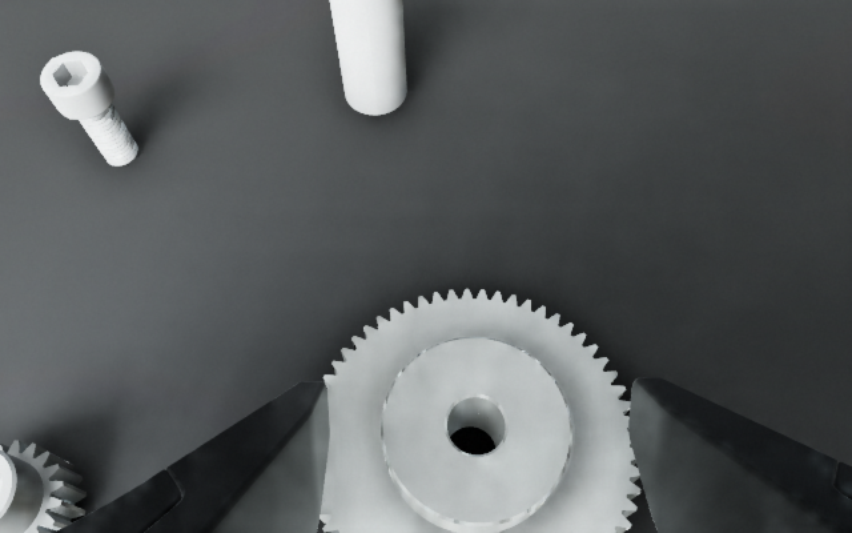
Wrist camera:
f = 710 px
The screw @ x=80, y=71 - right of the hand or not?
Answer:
nope
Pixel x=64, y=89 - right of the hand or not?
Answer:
nope
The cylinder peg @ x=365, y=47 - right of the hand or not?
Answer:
nope
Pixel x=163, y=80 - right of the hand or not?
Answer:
nope
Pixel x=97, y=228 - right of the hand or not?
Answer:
nope
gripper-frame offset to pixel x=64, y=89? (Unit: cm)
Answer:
8.4 centimetres left / 4.6 centimetres up / 5.3 centimetres forward
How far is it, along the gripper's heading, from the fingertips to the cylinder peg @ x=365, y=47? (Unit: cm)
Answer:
6.7 centimetres
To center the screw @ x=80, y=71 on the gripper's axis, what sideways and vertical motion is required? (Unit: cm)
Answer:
8.4 centimetres left / 4.9 centimetres up
